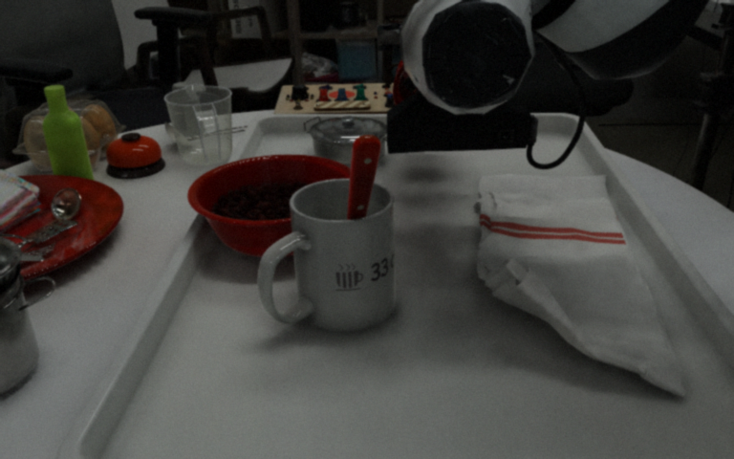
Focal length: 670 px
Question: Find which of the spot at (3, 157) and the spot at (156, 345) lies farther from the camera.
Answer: I'd go with the spot at (3, 157).

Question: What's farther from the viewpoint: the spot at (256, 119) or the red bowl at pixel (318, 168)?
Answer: The spot at (256, 119) is more distant.

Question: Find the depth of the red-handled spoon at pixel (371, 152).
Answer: Its depth is about 16.9 in.

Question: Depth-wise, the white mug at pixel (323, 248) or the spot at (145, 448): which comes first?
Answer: Closer: the spot at (145, 448)

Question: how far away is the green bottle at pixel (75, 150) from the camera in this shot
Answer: Maybe 30.5 in.

